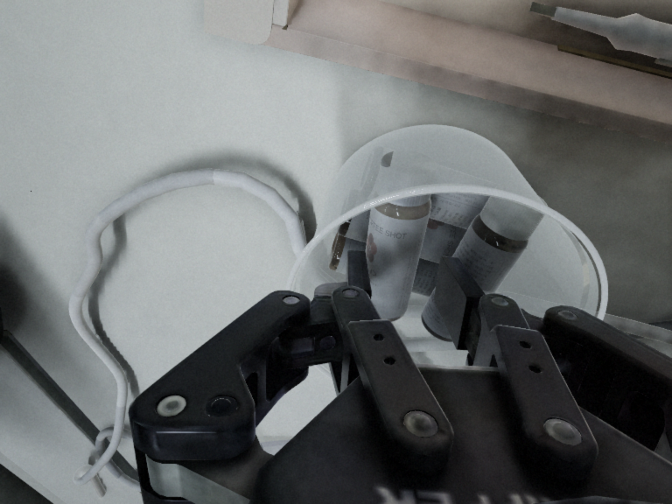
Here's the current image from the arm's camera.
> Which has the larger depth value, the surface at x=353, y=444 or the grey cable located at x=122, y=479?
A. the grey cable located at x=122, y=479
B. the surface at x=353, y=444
A
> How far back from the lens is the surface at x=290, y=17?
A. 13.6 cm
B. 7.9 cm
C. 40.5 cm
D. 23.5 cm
A
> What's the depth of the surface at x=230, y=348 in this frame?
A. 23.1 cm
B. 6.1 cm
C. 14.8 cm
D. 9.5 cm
D
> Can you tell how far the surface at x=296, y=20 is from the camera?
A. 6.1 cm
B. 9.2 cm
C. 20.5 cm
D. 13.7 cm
D
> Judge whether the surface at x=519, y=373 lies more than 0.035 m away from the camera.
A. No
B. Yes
B
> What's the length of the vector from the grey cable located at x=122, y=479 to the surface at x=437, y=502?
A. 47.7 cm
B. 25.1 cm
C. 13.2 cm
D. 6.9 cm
A
